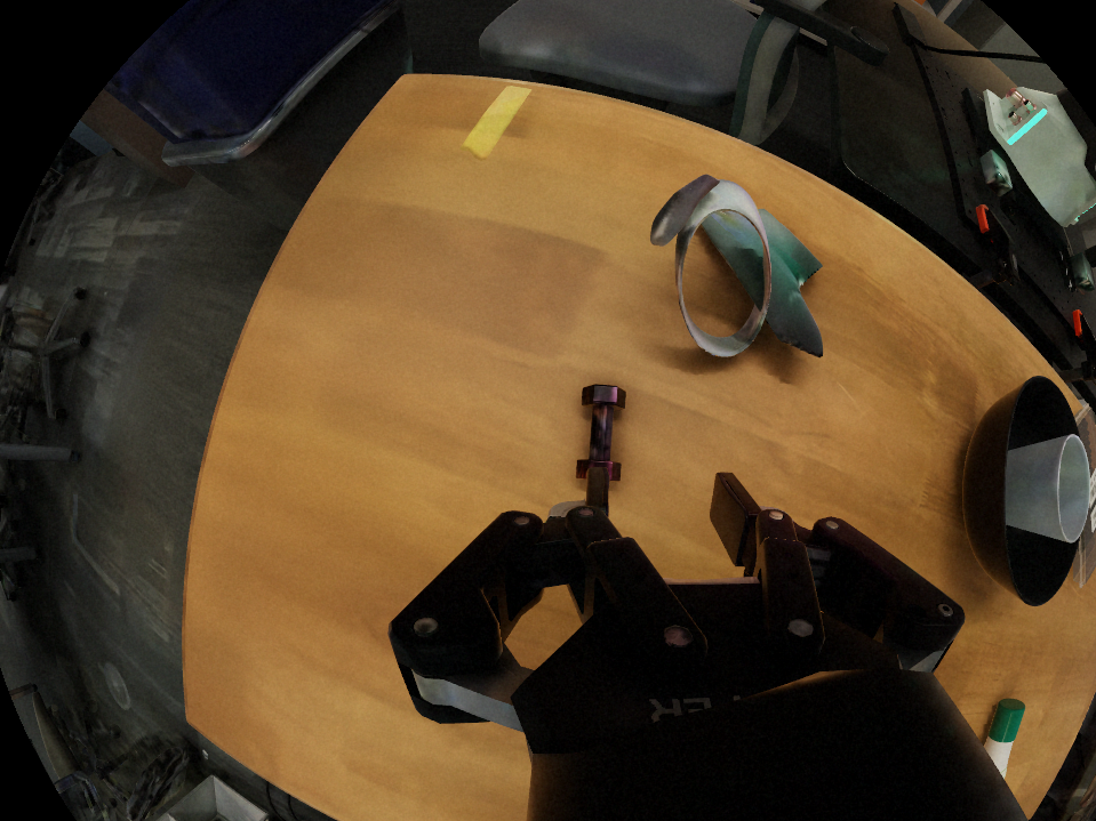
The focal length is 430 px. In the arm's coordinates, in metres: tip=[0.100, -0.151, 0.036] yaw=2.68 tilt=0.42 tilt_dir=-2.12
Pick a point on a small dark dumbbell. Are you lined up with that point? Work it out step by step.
Small dark dumbbell: pixel (607, 396)
Going straight down, the gripper lands at: (637, 488)
Gap right in the image ~ -0.019 m
Gap up in the image ~ 0.045 m
Image right, in the arm's axes = (cos(yaw), sin(yaw)) = (cos(2.68), sin(2.68)) = (-0.895, 0.445)
Image up, in the arm's axes = (-sin(yaw), cos(yaw)) = (-0.445, -0.895)
Move = gap right * image right + gap up * image up = -0.019 * (-0.895, 0.445) + 0.045 * (-0.445, -0.895) = (-0.003, -0.049) m
New position = tip + move = (0.100, -0.151) + (-0.003, -0.049) = (0.097, -0.200) m
Length of the move = sqrt((-0.003)**2 + (-0.049)**2) = 0.049 m
Lined up (within 0.02 m)? 0.049 >= 0.02, so no
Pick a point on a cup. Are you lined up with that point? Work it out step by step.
Cup: pixel (1031, 474)
Going straight down, the gripper lands at: (637, 488)
Gap right in the image ~ 0.280 m
Gap up in the image ~ 0.016 m
Image right, in the arm's axes = (cos(yaw), sin(yaw)) = (cos(2.68), sin(2.68)) = (-0.895, 0.445)
Image up, in the arm's axes = (-sin(yaw), cos(yaw)) = (-0.445, -0.895)
Move = gap right * image right + gap up * image up = 0.280 * (-0.895, 0.445) + 0.016 * (-0.445, -0.895) = (-0.258, 0.110) m
New position = tip + move = (0.100, -0.151) + (-0.258, 0.110) = (-0.158, -0.041) m
Length of the move = sqrt((-0.258)**2 + 0.110**2) = 0.280 m
Lined up (within 0.02 m)? 0.280 >= 0.02, so no
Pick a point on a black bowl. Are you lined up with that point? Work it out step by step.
Black bowl: pixel (1030, 573)
Going straight down, the gripper lands at: (637, 488)
Gap right in the image ~ 0.342 m
Gap up in the image ~ -0.064 m
Image right, in the arm's axes = (cos(yaw), sin(yaw)) = (cos(2.68), sin(2.68)) = (-0.895, 0.445)
Image up, in the arm's axes = (-sin(yaw), cos(yaw)) = (-0.445, -0.895)
Move = gap right * image right + gap up * image up = 0.342 * (-0.895, 0.445) + (-0.064) * (-0.445, -0.895) = (-0.278, 0.209) m
New position = tip + move = (0.100, -0.151) + (-0.278, 0.209) = (-0.178, 0.058) m
Length of the move = sqrt((-0.278)**2 + 0.209**2) = 0.348 m
Lined up (within 0.02 m)? 0.348 >= 0.02, so no
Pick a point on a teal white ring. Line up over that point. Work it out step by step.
Teal white ring: pixel (772, 292)
Going straight down, the gripper lands at: (637, 488)
Gap right in the image ~ 0.070 m
Gap up in the image ~ 0.110 m
Image right, in the arm's axes = (cos(yaw), sin(yaw)) = (cos(2.68), sin(2.68)) = (-0.895, 0.445)
Image up, in the arm's axes = (-sin(yaw), cos(yaw)) = (-0.445, -0.895)
Move = gap right * image right + gap up * image up = 0.070 * (-0.895, 0.445) + 0.110 * (-0.445, -0.895) = (-0.112, -0.067) m
New position = tip + move = (0.100, -0.151) + (-0.112, -0.067) = (-0.012, -0.218) m
Length of the move = sqrt((-0.112)**2 + (-0.067)**2) = 0.131 m
Lined up before the move (within 0.02 m)? 0.131 >= 0.02, so no
